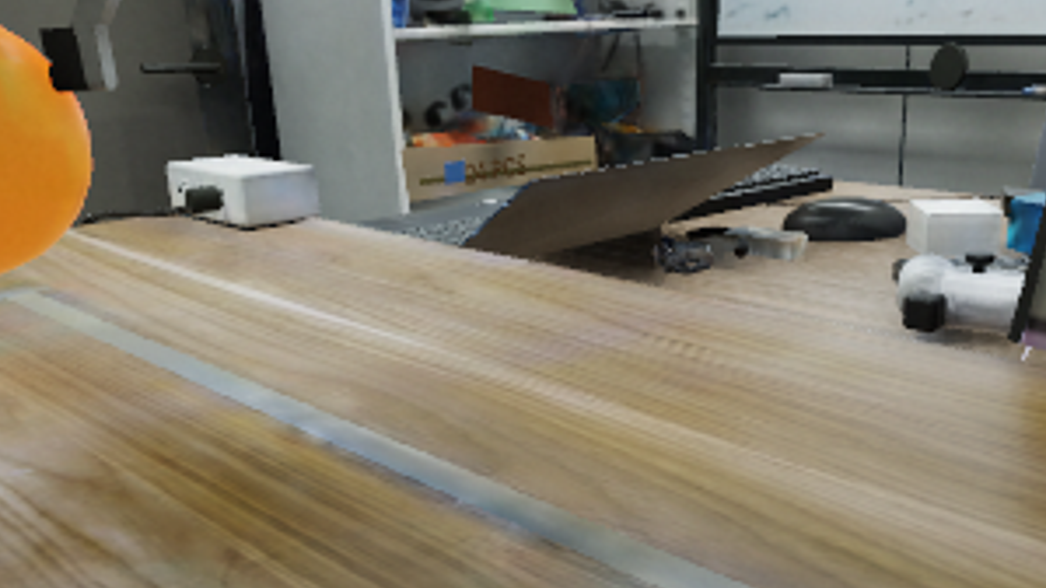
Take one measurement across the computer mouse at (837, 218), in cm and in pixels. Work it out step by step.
Real size ≈ 11.5 cm
Edge pixels: (784, 218), (905, 218)
Size in pixels = 905 − 784 = 121 px
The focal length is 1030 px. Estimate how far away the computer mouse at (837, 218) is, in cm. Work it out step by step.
Depth = focal length × real size / size in pixels = 1030 × 11.5 / 121 = 97.9 cm
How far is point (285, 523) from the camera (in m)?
0.359
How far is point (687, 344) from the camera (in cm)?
53.3
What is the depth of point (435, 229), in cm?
102.3
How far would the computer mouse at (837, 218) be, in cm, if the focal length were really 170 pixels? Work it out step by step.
Depth = focal length × real size / size in pixels = 170 × 11.5 / 121 = 16.2 cm
